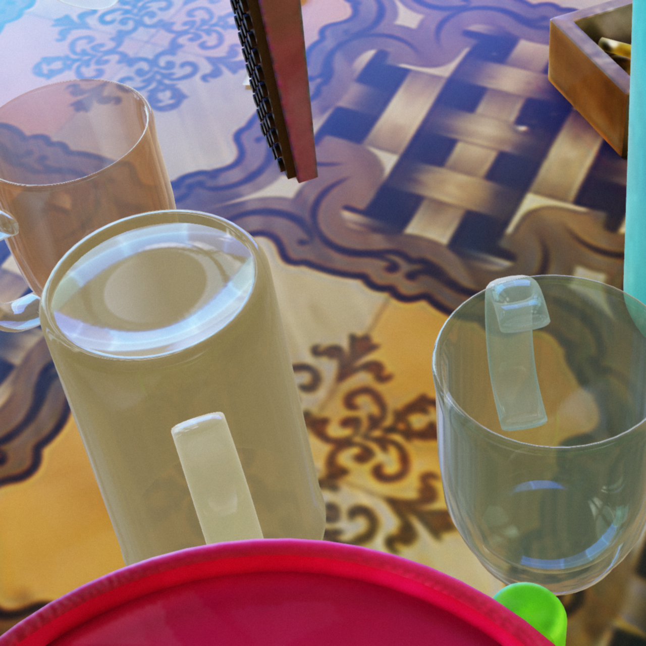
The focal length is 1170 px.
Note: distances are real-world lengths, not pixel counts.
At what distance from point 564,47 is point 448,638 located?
0.455 metres

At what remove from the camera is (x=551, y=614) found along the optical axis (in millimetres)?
303

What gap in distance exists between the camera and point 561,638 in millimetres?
301

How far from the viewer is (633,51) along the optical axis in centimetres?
41.1

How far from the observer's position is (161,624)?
202 mm

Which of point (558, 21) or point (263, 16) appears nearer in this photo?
point (263, 16)

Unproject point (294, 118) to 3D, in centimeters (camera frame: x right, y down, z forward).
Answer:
(-0.6, -4.3, 24.3)

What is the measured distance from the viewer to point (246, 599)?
20.4cm

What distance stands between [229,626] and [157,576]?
16mm

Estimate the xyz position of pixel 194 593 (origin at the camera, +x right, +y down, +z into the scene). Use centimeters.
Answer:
(-2.3, 4.8, 20.6)

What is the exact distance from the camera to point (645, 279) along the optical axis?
46.3cm

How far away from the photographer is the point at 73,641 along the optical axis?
0.202m

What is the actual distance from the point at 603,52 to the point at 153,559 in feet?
1.441

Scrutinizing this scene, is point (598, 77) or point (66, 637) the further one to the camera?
point (598, 77)

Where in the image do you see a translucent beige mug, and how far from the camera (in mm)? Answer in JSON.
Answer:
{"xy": [179, 434], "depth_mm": 344}

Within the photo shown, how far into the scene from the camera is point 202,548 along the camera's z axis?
8.12 inches

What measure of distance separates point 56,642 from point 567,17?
48.1 centimetres

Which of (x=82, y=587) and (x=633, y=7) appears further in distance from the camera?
(x=633, y=7)
